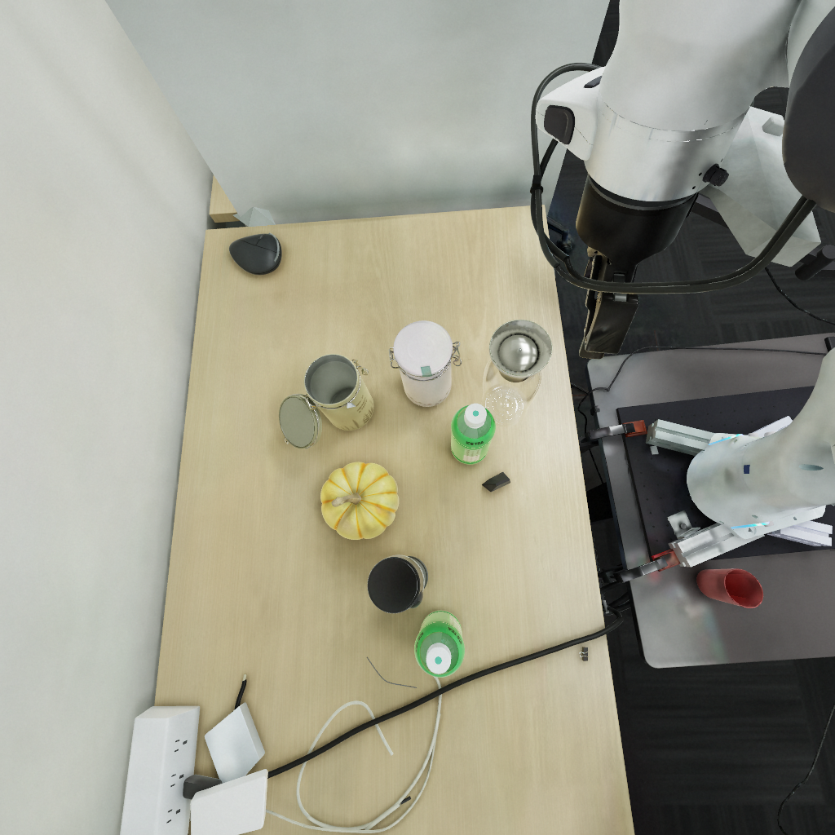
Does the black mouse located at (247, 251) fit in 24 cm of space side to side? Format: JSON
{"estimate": true}
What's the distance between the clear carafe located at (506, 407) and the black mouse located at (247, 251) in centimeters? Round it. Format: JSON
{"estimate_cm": 63}
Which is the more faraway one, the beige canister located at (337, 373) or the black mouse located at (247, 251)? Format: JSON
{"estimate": "black mouse"}
